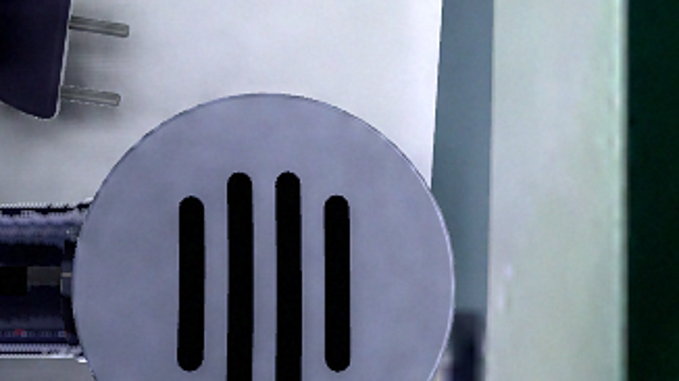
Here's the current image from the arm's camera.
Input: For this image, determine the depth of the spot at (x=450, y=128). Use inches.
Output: About 11.7 inches
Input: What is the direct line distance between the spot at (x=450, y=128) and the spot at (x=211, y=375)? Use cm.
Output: About 14.3 centimetres
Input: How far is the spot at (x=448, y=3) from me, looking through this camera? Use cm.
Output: About 29.9 centimetres
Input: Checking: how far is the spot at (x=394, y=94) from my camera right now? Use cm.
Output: About 29.1 centimetres
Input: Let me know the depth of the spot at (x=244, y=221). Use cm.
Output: About 18.0 centimetres
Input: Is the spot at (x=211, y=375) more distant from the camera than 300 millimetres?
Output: Nope
